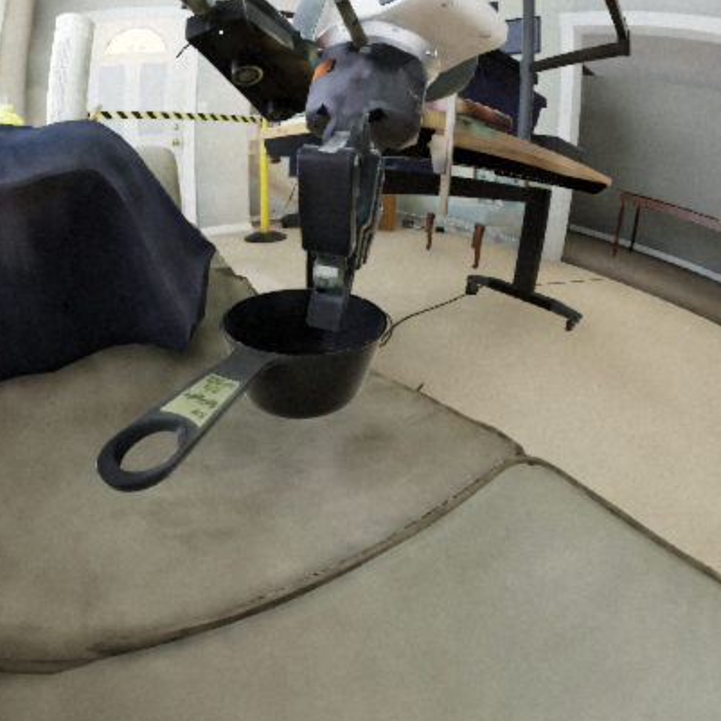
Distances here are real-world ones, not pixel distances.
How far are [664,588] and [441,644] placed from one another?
0.357 feet

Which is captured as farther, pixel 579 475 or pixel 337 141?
pixel 579 475

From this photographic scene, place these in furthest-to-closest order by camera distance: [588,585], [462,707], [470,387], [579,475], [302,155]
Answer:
[470,387] → [579,475] → [302,155] → [588,585] → [462,707]

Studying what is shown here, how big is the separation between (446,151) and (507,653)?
637 millimetres

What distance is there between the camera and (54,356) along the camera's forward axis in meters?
0.239

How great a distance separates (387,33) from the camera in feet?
0.527

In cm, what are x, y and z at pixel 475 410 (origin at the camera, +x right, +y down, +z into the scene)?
(31.4, 14.0, 99.4)

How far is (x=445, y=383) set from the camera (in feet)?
3.640

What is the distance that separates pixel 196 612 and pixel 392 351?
3.884ft

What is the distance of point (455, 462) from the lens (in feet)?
0.683

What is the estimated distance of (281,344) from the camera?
0.742ft

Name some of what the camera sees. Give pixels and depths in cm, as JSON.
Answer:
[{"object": "tower fan", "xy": [76, 71], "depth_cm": 78.6}]

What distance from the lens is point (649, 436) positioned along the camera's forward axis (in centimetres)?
87.2

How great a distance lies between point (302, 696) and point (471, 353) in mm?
1279

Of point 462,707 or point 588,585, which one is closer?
point 462,707

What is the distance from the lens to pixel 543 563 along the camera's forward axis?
131 mm

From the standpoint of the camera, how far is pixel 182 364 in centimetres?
29.9

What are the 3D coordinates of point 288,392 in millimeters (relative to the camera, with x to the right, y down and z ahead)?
(-31, 14, 158)
